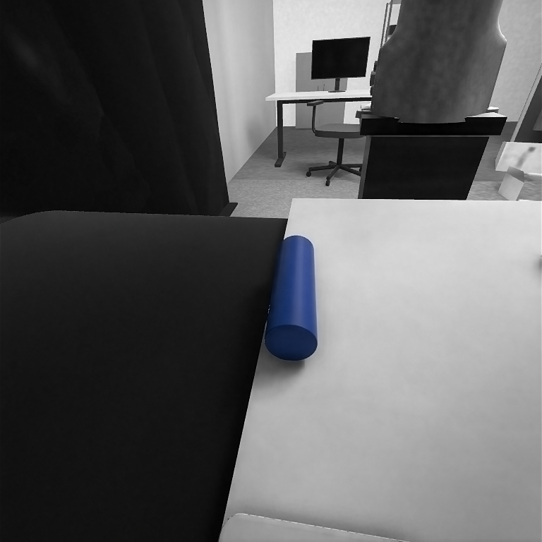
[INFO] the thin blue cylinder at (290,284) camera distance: 8.7 cm
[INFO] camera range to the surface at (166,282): 12.5 cm
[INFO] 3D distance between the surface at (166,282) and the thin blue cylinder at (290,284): 6.5 cm
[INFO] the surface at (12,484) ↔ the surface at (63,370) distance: 3.1 cm
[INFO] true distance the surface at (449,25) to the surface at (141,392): 45.2 cm
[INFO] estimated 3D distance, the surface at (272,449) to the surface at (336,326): 4.2 cm
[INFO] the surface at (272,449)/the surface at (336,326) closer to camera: the surface at (272,449)
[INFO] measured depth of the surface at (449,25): 31.4 cm
